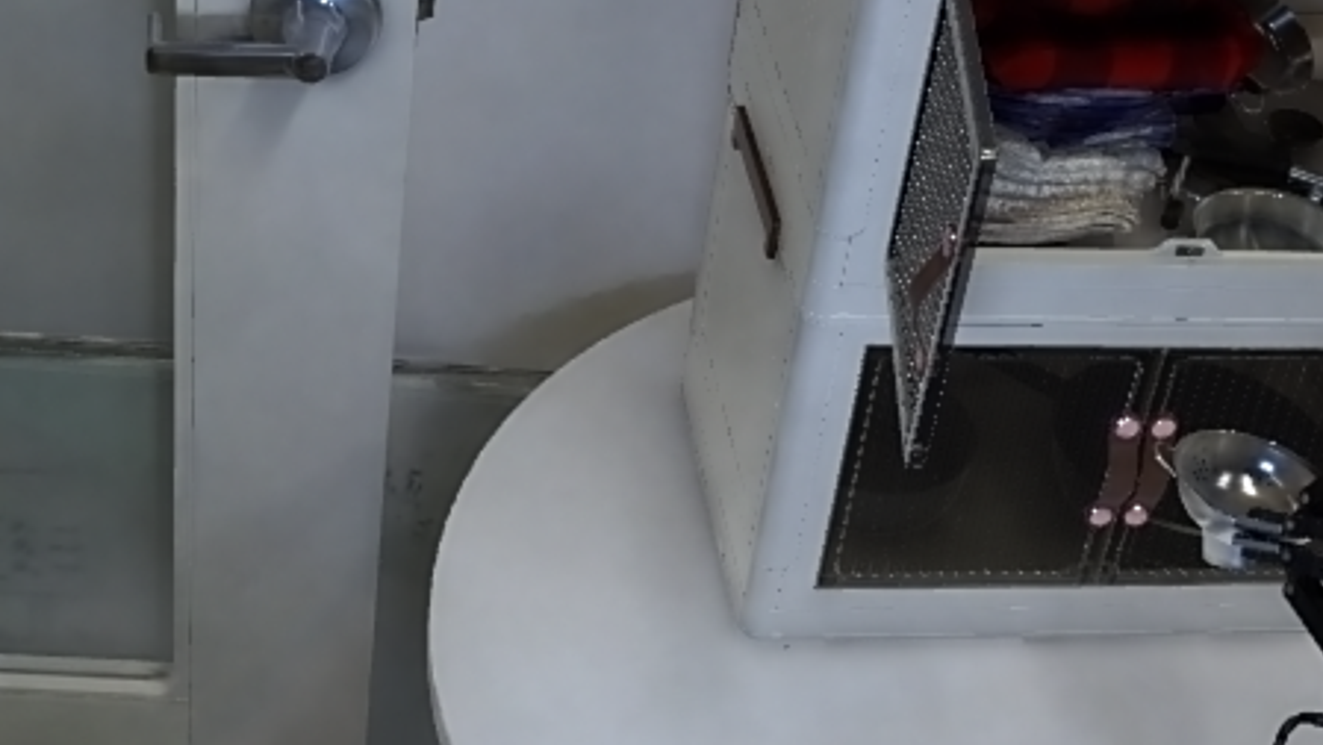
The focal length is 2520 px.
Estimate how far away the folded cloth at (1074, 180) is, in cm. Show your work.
Physical size ≈ 6.2 cm
Edge pixels: (1067, 241), (1079, 147)
Apparent size = √((1079 - 1067)² + (241 - 147)²) = 95 px
Distance = focal length · physical size / apparent size = 2520 · 6.2 / 95 = 164.5 cm
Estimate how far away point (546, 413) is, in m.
1.866
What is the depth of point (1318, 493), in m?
1.396
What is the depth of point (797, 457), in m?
1.600
